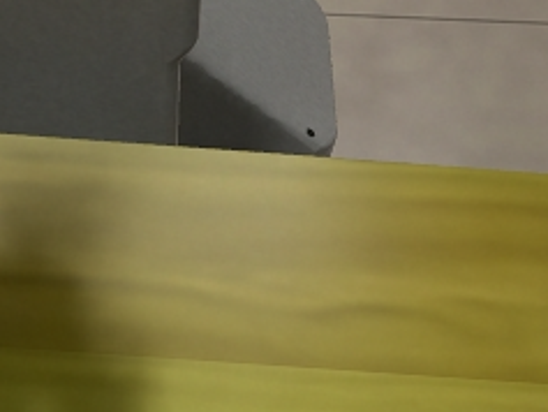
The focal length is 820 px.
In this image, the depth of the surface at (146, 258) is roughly 298 millimetres.
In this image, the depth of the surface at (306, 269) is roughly 304 millimetres.
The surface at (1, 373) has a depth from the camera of 269 millimetres.
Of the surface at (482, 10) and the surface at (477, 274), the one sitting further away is the surface at (482, 10).
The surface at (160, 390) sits 273 millimetres from the camera.
